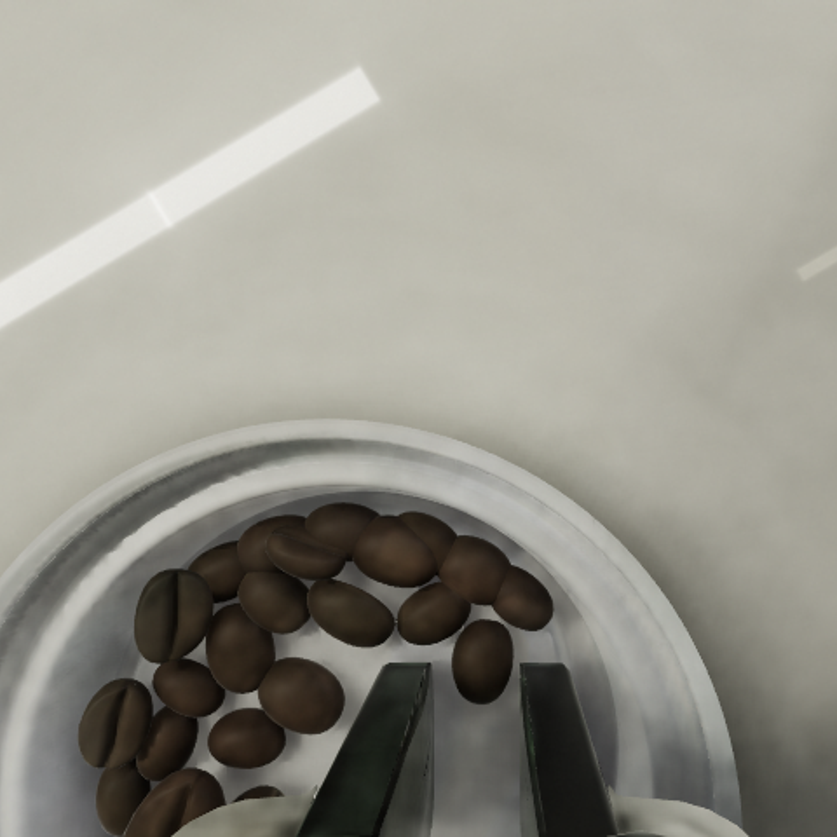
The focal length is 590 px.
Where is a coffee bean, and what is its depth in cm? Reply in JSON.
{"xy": [316, 693], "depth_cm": 7.6}
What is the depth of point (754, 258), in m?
0.086
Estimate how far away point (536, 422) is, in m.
0.086
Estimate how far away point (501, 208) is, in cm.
8.6
